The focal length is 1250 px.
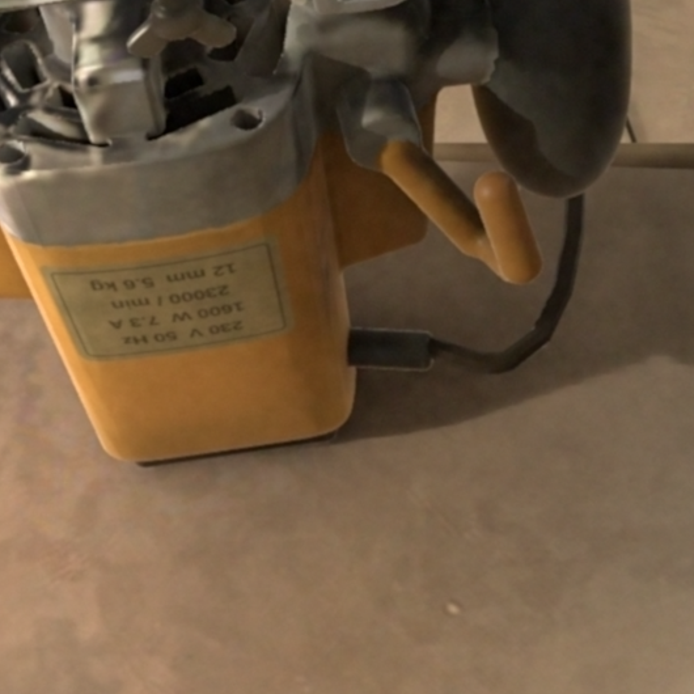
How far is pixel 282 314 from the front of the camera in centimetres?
35.7

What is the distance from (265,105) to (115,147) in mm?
37

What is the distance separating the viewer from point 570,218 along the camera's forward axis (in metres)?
0.442

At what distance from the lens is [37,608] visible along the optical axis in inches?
16.62

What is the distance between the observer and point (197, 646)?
40.9cm

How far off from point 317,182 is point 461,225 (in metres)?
0.041

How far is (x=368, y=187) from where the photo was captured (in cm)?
35.9

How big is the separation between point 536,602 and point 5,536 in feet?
0.602

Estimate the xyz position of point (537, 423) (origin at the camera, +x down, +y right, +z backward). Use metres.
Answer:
(0.027, 0.068, -0.447)

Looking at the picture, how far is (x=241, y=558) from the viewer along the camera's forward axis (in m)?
0.426

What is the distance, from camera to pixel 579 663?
1.294 ft

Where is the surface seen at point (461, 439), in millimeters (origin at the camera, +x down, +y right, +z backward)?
(33, 41, -446)

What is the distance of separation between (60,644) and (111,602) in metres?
0.021

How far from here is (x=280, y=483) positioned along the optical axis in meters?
0.442

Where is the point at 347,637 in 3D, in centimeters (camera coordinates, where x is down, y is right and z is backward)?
(9.3, 0.0, -40.6)

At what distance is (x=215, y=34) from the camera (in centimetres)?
25.9

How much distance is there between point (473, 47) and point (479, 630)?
186 mm
